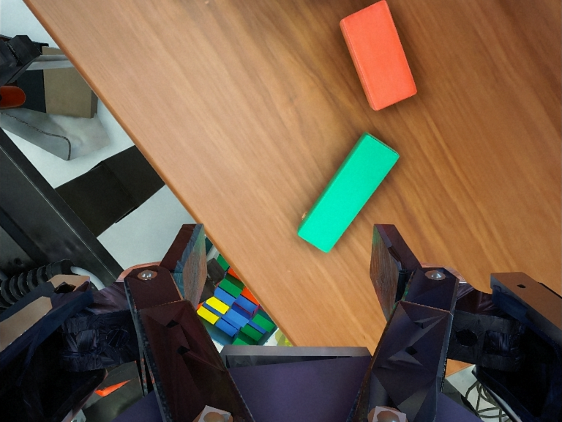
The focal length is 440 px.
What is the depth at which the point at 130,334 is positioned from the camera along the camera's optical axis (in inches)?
4.36

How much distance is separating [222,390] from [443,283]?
6.4 cm

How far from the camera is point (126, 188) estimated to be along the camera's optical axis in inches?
24.28

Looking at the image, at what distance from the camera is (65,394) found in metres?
0.105

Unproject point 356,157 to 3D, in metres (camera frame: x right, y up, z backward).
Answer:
(0.053, 0.037, -0.310)

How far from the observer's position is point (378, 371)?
0.241ft

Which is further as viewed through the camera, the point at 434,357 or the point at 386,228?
the point at 386,228

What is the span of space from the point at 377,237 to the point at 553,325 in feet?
0.209

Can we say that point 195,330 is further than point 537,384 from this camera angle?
No

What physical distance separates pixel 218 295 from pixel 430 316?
3.656 ft

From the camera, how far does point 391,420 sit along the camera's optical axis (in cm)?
6.3

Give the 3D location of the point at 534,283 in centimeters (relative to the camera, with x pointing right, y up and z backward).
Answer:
(6.2, -1.8, -10.8)

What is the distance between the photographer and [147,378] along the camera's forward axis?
9.1cm

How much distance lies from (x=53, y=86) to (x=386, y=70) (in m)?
1.007

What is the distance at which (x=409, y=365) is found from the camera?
75 millimetres

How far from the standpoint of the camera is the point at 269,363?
94 mm

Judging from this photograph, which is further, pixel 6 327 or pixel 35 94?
pixel 35 94
